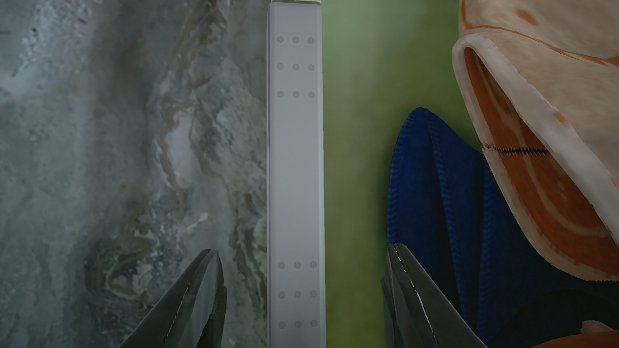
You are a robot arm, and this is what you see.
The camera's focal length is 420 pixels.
[INFO] camera range to point [108, 180]: 0.16 m
[INFO] distance from camera to point [129, 340]: 0.07 m
[INFO] camera range to point [255, 170]: 0.17 m
[INFO] point [30, 63] to point [108, 180] dist: 0.05 m
[INFO] point [30, 63] observed depth: 0.16 m
[INFO] point [439, 283] camera depth: 0.17 m
